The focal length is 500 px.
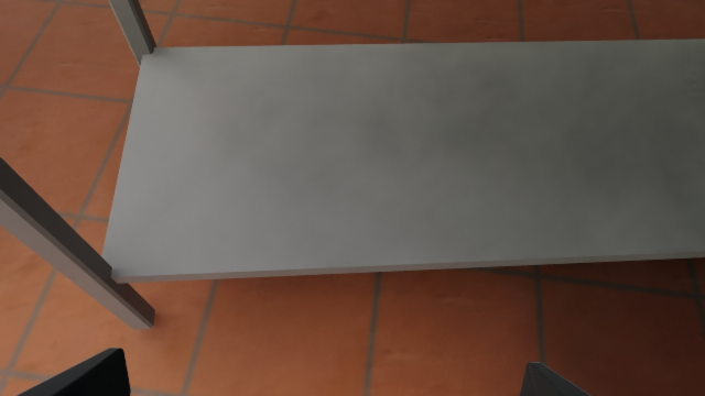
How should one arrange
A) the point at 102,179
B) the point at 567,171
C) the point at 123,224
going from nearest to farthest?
the point at 123,224
the point at 567,171
the point at 102,179

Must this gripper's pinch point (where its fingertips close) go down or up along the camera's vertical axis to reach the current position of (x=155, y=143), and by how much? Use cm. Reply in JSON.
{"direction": "up", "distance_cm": 13.2}

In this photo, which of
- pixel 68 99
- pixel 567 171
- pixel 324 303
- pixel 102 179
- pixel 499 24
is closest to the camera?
pixel 567 171

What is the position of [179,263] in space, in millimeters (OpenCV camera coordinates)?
(-254, 96, 732)

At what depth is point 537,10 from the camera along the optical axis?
4.387ft

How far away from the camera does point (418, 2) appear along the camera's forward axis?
1.339 m

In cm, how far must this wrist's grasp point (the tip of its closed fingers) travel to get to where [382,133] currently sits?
76.7

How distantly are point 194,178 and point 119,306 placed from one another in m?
0.227

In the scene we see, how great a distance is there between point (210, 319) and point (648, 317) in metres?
0.797

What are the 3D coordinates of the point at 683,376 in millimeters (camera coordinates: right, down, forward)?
(574, 310, 866)

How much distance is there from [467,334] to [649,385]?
1.034 ft

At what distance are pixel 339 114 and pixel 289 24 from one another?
52.0 centimetres

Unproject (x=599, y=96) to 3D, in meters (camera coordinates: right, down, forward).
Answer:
(0.456, -0.188, 0.921)

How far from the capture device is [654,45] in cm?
99.3

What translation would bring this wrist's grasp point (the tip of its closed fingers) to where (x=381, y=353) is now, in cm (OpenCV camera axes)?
(5.7, 23.1, 75.8)

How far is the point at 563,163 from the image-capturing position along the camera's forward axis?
0.842 m

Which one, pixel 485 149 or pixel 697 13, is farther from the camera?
pixel 697 13

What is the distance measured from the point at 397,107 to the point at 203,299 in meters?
0.496

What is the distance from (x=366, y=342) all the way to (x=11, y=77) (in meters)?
1.021

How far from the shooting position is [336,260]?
0.741m

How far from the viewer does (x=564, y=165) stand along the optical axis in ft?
2.755

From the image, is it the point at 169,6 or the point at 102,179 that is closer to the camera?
the point at 102,179

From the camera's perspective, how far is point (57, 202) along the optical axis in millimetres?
1003

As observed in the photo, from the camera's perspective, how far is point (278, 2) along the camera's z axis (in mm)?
1324

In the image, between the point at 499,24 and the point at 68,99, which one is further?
the point at 499,24

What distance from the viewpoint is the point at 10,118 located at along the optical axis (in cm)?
110.6

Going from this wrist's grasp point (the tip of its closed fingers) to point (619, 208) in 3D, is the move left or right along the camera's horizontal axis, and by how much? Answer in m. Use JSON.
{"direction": "right", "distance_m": 0.434}
